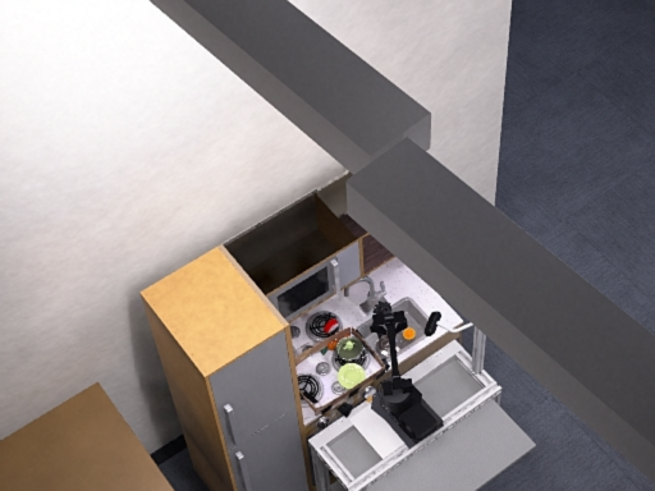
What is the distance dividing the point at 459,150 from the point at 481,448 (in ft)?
3.568

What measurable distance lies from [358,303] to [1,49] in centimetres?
185.0

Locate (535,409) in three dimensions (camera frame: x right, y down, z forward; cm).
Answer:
(78.6, 62.1, 486.8)

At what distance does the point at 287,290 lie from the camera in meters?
3.867

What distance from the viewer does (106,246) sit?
376.2 centimetres

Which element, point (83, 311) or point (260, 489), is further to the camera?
point (260, 489)

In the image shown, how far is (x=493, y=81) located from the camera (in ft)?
14.545

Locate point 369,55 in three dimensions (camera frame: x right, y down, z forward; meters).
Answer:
(0.126, -0.577, 3.909)

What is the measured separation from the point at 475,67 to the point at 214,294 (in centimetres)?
121.5

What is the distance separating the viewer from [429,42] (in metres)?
4.053

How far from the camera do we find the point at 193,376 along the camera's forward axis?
3801mm

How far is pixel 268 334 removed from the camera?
12.239ft

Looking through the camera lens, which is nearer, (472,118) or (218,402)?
(218,402)

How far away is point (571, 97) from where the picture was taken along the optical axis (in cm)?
577.6

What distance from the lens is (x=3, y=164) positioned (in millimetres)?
3285

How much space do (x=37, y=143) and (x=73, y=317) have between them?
0.758 metres

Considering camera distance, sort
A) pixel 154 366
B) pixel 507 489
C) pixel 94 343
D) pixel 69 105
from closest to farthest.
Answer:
pixel 69 105 → pixel 94 343 → pixel 154 366 → pixel 507 489

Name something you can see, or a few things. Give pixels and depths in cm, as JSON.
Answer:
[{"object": "metal pot", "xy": [351, 353], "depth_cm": 437.6}, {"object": "freezer door", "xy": [257, 402], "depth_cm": 395.1}, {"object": "microwave door", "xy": [299, 293], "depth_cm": 392.3}]
